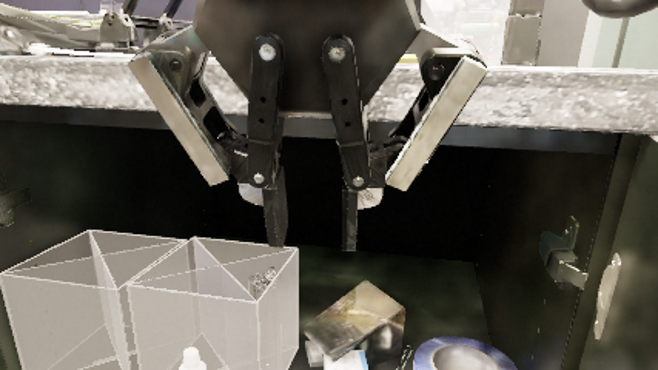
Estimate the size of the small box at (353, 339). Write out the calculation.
Real size ≈ 12.3 cm
Edge pixels: (328, 359), (400, 304)
Size in pixels = √((400 - 328)² + (359 - 304)²) = 91 px
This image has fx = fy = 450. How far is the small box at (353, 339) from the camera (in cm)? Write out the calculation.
Depth = focal length × real size / size in pixels = 450 × 12.3 / 91 = 60.8 cm
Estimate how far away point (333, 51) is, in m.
0.162
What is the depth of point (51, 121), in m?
0.400
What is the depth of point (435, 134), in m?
0.179
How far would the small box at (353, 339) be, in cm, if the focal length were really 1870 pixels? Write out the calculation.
Depth = focal length × real size / size in pixels = 1870 × 12.3 / 91 = 252.8 cm
